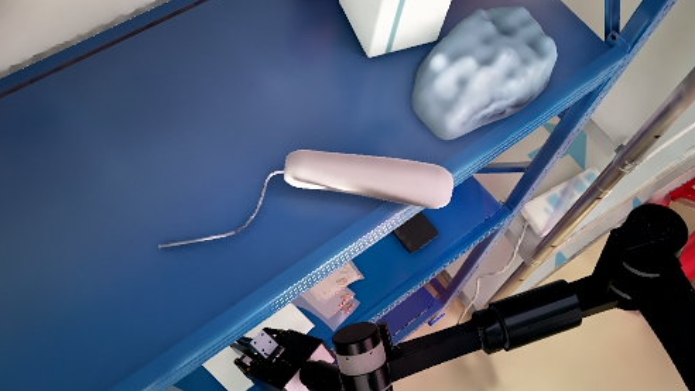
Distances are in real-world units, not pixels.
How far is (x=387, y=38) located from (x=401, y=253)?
53.7cm

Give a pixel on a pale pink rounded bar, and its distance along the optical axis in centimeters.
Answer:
[351, 178], 80.2 centimeters

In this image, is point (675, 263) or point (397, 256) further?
point (397, 256)

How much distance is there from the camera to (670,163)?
1795mm

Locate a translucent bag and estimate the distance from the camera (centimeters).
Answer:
(336,299), 129.0 centimeters

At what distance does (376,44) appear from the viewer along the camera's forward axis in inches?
36.32

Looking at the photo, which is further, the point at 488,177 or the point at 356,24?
the point at 488,177

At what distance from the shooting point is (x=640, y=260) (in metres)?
0.87

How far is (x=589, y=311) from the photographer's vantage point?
94.6 cm

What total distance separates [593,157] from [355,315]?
81.5 centimetres

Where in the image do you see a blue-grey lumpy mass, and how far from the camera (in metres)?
(454,85), 0.899 metres

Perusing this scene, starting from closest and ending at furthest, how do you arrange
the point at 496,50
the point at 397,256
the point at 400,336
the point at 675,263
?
1. the point at 675,263
2. the point at 496,50
3. the point at 397,256
4. the point at 400,336

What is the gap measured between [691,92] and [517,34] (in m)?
0.31

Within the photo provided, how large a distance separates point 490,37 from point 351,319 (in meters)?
0.59

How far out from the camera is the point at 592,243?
216.2 cm

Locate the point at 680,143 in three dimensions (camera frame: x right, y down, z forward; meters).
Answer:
(0.847, -0.133, 1.830)

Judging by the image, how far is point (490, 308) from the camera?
963 mm

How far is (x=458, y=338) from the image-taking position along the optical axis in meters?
0.92

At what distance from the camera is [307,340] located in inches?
42.17

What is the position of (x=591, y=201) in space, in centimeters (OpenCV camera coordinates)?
(45.8, 1.1, 135.7)
